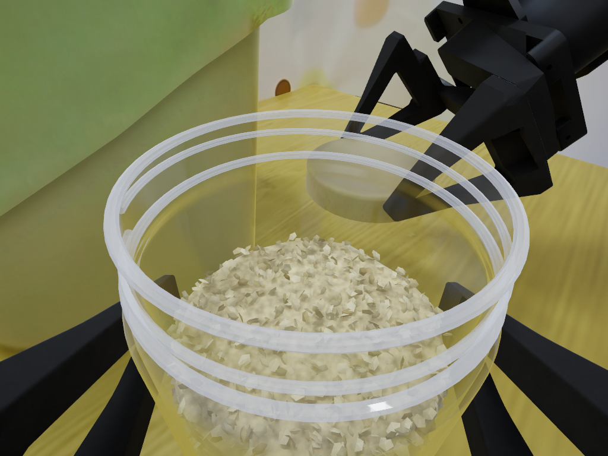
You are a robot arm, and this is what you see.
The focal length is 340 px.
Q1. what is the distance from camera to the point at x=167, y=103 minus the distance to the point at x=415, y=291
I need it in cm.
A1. 4.4 cm

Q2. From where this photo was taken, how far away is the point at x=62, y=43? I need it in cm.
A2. 12.0 cm

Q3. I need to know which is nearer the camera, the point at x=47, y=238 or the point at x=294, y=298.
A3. The point at x=294, y=298

